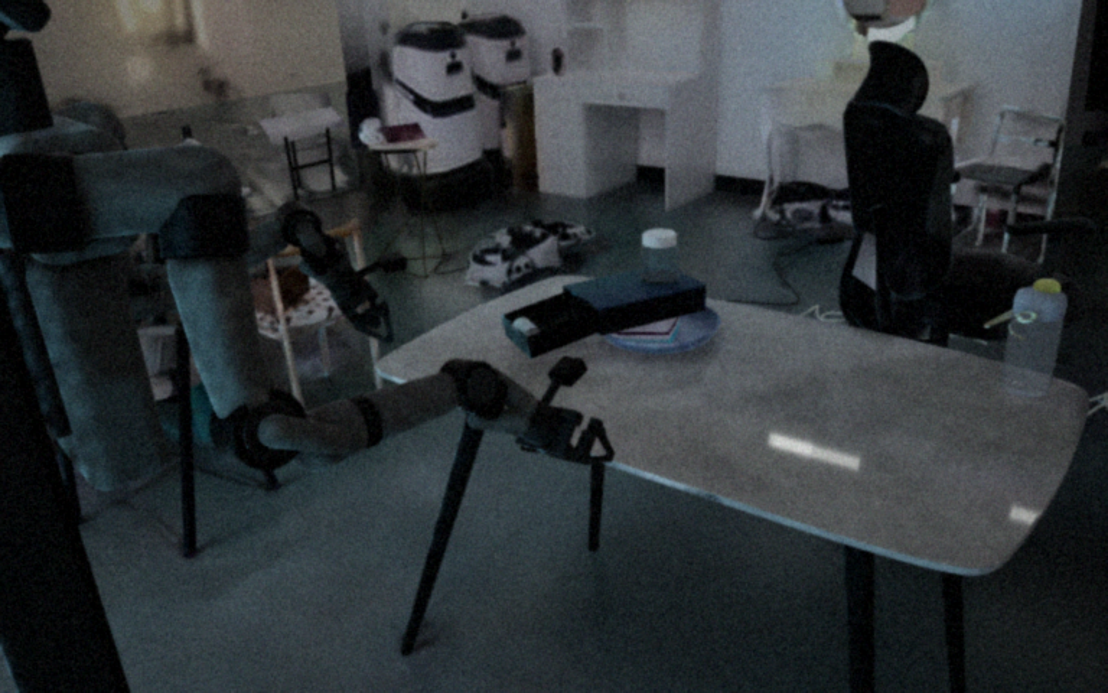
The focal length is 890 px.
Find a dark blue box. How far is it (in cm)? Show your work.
Location: (590, 315)
Edge pixels: (504, 334), (697, 280)
Span in the image = √((697 − 504)² + (334 − 280)²) = 200 px
Physical span ≈ 40.0 cm
Distance = focal length × physical span / span in the image = 890 × 40.0 / 200 = 178.0 cm
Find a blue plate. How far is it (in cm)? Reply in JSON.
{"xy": [696, 337], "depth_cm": 178.2}
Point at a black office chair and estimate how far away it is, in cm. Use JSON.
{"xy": [887, 290], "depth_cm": 265.8}
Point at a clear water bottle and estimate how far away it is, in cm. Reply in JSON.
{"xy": [1027, 354], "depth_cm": 146.2}
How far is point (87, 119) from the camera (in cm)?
112.6
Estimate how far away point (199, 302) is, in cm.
89.5
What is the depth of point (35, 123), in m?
0.94
